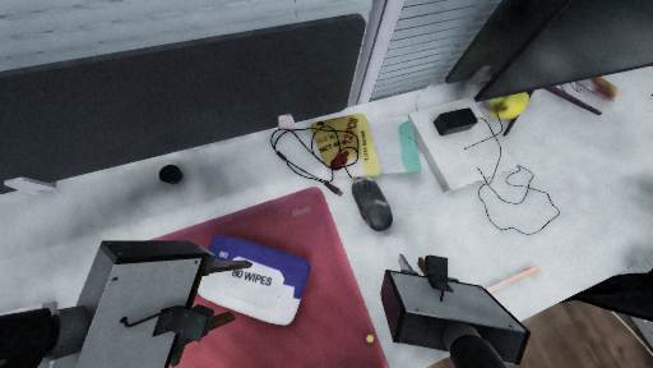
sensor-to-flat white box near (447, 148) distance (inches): 21.3
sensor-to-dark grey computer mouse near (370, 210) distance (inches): 18.6
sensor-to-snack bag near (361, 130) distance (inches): 21.7
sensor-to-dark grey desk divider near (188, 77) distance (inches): 13.8
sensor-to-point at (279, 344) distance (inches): 16.0
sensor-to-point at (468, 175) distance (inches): 20.5
